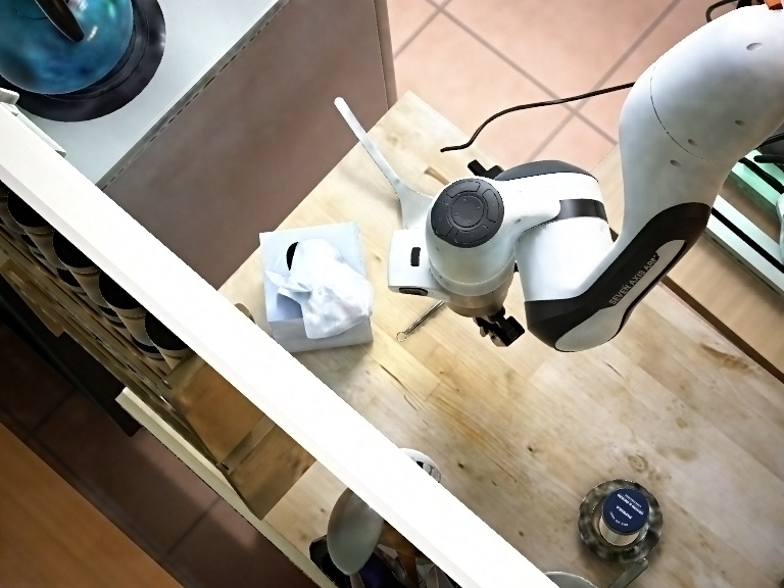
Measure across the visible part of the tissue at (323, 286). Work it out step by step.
Actual size ≈ 11.4 cm
Edges: (297, 245), (349, 327)
Apparent size = √((349 - 297)² + (327 - 245)²) = 97 px
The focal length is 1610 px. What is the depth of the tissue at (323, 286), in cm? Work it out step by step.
Depth = focal length × actual size / apparent size = 1610 × 11.4 / 97 = 189.2 cm
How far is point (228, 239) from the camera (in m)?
2.526
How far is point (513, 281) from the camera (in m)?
1.963
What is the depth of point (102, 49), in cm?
200.4
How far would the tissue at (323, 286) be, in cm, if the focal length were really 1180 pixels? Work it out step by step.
Depth = focal length × actual size / apparent size = 1180 × 11.4 / 97 = 138.7 cm
